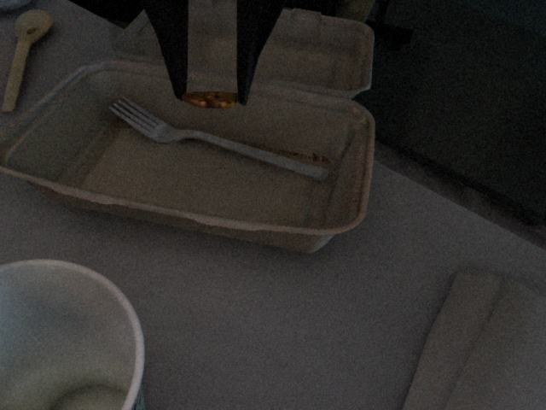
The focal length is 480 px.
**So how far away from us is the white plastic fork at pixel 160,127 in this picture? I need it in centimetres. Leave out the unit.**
39.9

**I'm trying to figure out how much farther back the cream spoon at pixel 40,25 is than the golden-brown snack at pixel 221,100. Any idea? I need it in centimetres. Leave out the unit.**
23.2

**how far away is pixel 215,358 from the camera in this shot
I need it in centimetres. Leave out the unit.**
28.9

